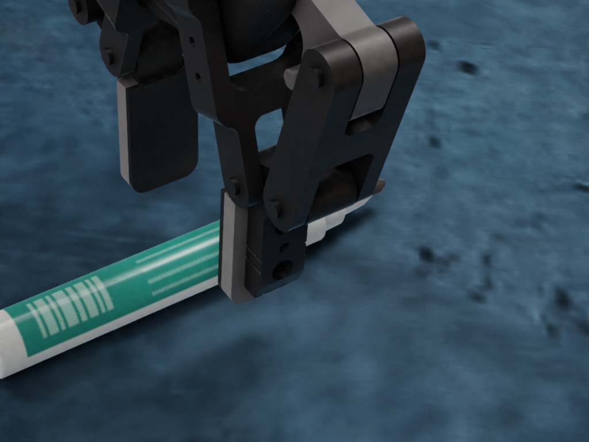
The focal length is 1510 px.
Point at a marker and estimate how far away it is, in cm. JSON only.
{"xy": [108, 304], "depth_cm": 40.7}
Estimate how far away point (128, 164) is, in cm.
42.6
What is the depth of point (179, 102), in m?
0.422
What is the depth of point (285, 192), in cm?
34.9
